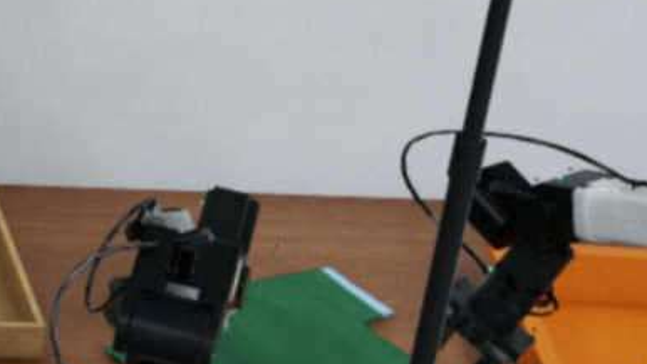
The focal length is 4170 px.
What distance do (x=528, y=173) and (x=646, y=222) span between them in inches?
33.08

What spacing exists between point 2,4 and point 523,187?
70.7cm

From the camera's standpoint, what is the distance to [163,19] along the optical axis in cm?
466.7

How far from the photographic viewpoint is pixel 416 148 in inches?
190.69

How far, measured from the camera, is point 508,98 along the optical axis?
15.886 feet

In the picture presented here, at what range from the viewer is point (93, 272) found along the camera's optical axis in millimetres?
4133

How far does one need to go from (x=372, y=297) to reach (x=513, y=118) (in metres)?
0.340

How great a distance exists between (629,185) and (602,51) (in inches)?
29.42

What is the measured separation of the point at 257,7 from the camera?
469.2cm

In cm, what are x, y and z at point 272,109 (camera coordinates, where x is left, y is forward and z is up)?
(5.8, 476.5, 8.2)

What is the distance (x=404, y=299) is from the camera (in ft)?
15.297

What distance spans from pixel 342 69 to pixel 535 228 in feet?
2.204

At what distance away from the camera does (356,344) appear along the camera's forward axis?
178.88 inches

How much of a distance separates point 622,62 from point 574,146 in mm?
119

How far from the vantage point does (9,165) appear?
4.710 meters

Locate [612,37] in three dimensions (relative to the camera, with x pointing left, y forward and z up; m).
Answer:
(-0.335, 4.838, 0.167)

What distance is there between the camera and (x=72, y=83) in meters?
4.678

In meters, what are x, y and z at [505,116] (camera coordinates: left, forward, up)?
(-0.211, 4.854, 0.076)
